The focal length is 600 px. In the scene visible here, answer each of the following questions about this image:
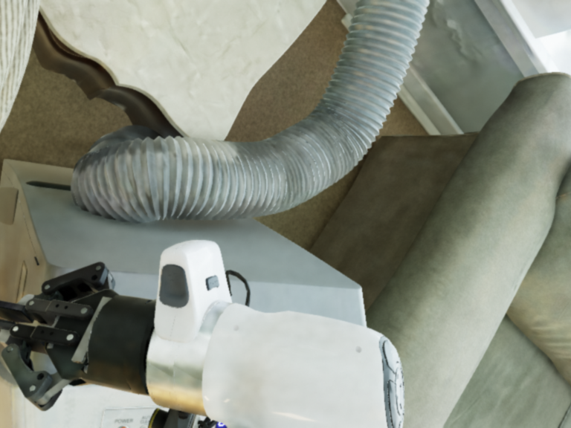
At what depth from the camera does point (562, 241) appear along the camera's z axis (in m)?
1.237

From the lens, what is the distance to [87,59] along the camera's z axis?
92.4 cm

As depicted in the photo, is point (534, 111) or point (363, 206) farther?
point (363, 206)

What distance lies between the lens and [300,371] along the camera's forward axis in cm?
39.2

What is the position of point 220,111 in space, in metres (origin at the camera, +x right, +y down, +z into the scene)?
(-0.107, -0.168, 0.977)

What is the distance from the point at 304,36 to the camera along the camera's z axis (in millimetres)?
1736

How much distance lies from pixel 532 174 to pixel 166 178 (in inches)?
29.01

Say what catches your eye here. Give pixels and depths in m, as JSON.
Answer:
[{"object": "exhaust hose", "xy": [375, 44], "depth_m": 1.055}]

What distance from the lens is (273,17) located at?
1.023 metres

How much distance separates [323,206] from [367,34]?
2.582 ft

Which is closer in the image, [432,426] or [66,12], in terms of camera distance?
[66,12]

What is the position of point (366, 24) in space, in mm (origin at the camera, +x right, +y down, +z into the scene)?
(142, -334, 1059)

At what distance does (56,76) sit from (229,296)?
109.9 cm

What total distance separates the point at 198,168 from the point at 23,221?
27.3 centimetres

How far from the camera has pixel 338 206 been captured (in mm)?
1775

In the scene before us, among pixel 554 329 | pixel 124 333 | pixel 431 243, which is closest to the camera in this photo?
pixel 124 333

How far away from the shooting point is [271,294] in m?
0.782

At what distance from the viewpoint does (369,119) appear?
107.4cm
